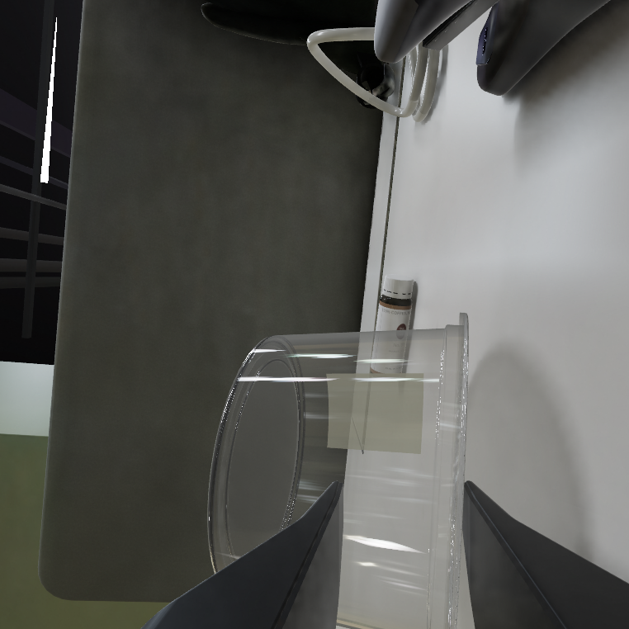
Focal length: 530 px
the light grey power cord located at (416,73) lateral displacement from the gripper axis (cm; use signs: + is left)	-1.8
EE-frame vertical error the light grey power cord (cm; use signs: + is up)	22.6
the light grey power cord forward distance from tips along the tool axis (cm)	22.8
